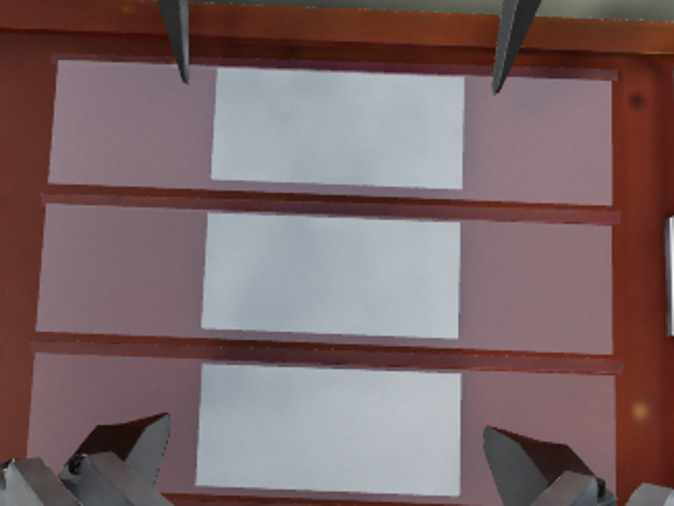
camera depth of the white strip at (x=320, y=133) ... 254 mm
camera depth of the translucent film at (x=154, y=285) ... 241 mm
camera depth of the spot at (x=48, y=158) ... 251 mm
